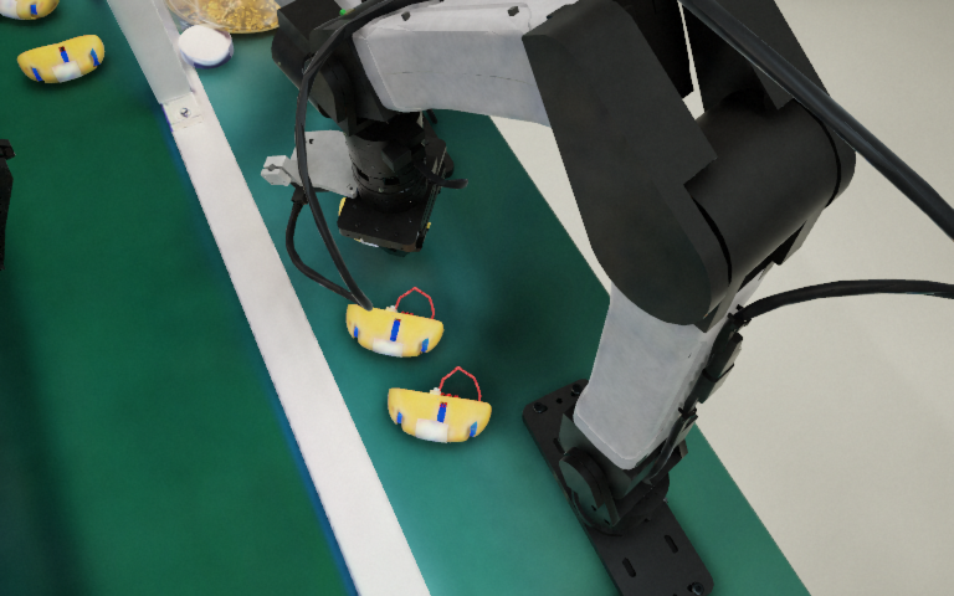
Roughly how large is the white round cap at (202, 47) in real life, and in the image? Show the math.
Physical size ≈ 5.8 cm
Opposite edges: (178, 47), (233, 47)
Size in pixels = 233 - 178 = 55 px
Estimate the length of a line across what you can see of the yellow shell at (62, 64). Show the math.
Physical size ≈ 4.1 cm
Opposite edges: (57, 43), (67, 80)
Size in pixels = √((67 - 57)² + (80 - 43)²) = 38 px
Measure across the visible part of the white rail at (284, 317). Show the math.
Physical size ≈ 5.0 cm
Opposite edges: (252, 332), (302, 310)
Size in pixels = √((302 - 252)² + (332 - 310)²) = 55 px
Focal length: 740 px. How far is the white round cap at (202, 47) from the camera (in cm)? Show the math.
Distance = focal length · physical size / size in pixels = 740 · 5.8 / 55 = 78.0 cm
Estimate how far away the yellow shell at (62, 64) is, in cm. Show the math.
Distance = focal length · physical size / size in pixels = 740 · 4.1 / 38 = 79.8 cm
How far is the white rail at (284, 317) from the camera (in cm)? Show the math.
Distance = focal length · physical size / size in pixels = 740 · 5.0 / 55 = 67.3 cm
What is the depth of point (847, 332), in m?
1.55
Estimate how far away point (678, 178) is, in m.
0.26
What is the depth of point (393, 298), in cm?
70.5
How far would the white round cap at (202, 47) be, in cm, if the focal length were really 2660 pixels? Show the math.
Distance = focal length · physical size / size in pixels = 2660 · 5.8 / 55 = 280.5 cm
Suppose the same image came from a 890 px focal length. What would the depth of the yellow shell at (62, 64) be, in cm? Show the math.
Distance = focal length · physical size / size in pixels = 890 · 4.1 / 38 = 96.0 cm
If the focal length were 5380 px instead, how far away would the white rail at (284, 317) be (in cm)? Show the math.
Distance = focal length · physical size / size in pixels = 5380 · 5.0 / 55 = 489.1 cm
